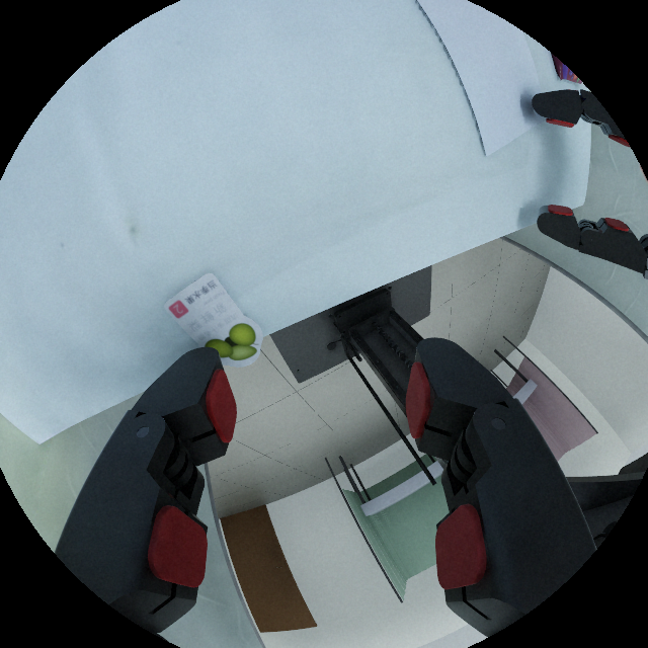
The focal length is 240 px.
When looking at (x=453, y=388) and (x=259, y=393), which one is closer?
(x=453, y=388)

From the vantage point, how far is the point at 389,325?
655 millimetres

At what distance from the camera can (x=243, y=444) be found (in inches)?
62.75

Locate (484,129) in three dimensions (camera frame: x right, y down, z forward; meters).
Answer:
(0.127, -0.154, 0.118)

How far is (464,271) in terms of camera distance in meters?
1.410

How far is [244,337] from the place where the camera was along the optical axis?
15.5 centimetres

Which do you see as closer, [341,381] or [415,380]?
[415,380]

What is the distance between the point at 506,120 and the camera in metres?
0.117

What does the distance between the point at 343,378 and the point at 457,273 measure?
1.003 m

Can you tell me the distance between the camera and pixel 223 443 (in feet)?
0.338

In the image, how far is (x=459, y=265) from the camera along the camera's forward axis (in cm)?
135.5

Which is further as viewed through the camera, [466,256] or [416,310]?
[466,256]

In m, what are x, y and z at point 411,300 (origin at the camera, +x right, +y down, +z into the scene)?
(0.275, -0.075, 0.730)

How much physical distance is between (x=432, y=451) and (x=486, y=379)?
0.137 ft

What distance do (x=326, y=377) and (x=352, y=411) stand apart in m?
0.598

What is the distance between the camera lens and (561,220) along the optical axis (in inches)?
5.79

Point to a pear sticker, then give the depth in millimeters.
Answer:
(215,323), 140 millimeters

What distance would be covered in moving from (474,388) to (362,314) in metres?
0.579
